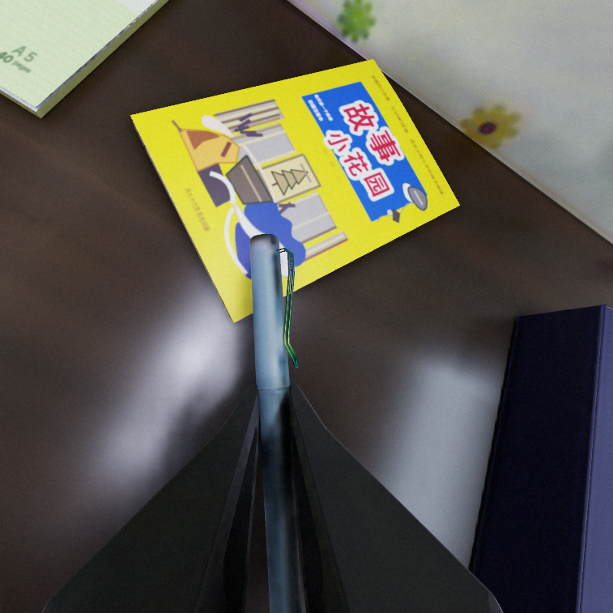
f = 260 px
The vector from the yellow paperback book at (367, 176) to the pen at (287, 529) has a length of 0.209 m.
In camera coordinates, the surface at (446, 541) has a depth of 0.187 m.
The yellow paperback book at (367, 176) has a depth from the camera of 0.197 m.
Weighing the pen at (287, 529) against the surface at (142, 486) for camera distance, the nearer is the pen at (287, 529).
